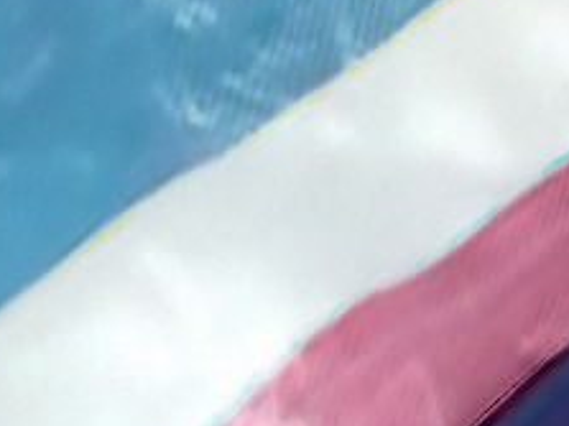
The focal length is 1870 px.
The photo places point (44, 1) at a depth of 437 mm.
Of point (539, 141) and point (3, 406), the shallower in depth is point (3, 406).
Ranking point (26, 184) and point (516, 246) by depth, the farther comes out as point (516, 246).
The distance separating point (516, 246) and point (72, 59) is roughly 146 mm.
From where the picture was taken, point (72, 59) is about 445 mm away.
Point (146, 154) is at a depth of 460 mm.
